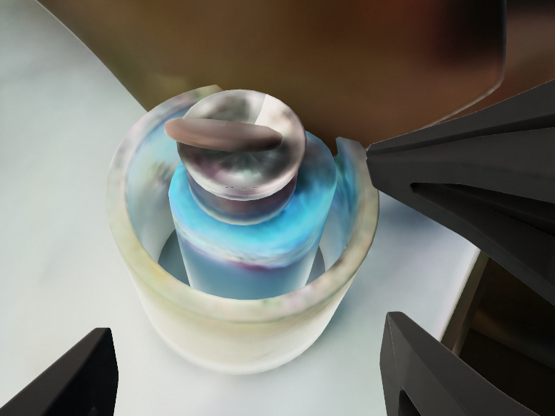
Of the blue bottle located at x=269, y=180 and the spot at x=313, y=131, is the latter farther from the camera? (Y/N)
Y
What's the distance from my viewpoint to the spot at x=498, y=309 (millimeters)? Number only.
894
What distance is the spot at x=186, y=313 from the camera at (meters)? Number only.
0.172
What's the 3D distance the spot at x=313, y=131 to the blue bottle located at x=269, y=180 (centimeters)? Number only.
5.3
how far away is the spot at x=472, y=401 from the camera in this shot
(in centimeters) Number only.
7.4
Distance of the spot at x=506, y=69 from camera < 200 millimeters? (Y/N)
N
